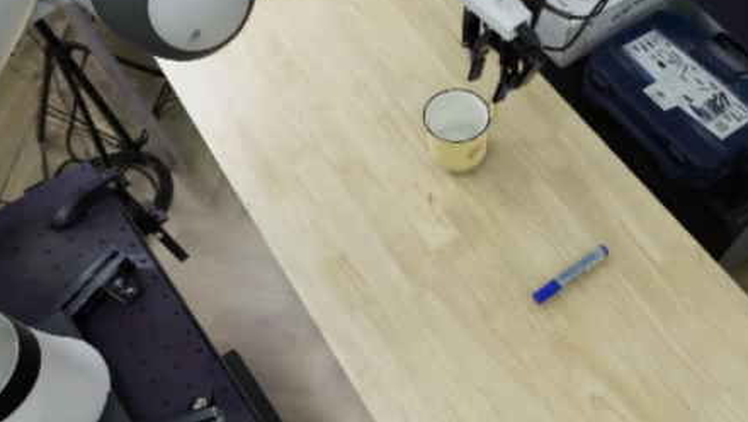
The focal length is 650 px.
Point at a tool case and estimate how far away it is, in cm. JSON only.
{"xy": [708, 130], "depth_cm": 129.5}
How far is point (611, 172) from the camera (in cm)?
99.2
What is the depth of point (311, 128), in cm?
102.6
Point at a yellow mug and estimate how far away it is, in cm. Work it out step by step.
Pixel: (466, 119)
Endpoints: (460, 88), (460, 170)
Size in the image = 170 - 88 = 82 px
True size ≈ 11.8 cm
Distance from the camera = focal length · true size / size in the image = 650 · 11.8 / 82 = 93.5 cm
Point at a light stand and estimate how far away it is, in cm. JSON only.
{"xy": [56, 50], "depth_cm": 141.4}
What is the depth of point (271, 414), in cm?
140.3
